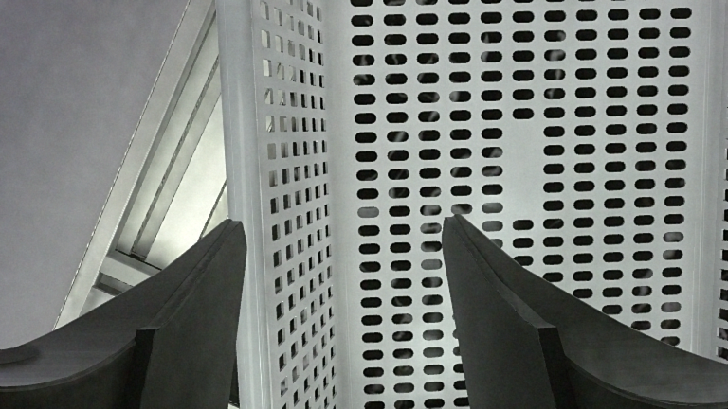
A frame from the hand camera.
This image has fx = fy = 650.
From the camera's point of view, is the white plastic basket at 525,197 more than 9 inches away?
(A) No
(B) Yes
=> B
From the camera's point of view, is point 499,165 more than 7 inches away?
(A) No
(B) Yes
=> B
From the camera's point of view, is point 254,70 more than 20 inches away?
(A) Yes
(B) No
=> B
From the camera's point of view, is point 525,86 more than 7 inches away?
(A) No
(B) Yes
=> B
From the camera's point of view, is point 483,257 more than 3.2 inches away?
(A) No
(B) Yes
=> B
